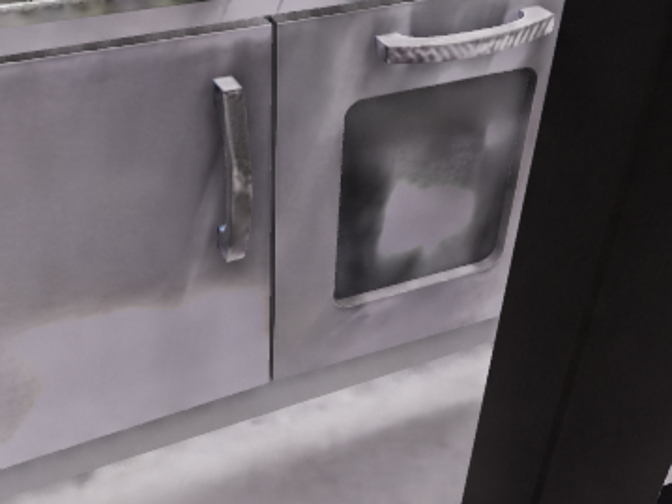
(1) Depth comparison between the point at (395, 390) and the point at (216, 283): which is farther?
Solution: point at (395, 390)
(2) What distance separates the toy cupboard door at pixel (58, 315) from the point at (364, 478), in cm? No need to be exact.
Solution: 26
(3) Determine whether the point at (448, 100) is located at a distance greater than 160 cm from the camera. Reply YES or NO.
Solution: NO
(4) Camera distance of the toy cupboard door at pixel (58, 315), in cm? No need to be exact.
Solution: 57
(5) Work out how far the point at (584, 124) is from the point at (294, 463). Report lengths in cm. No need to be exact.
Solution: 44
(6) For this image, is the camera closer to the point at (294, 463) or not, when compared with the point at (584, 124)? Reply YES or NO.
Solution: NO
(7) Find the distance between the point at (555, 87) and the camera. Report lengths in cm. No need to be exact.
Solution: 33
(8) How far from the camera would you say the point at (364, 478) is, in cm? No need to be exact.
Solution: 69
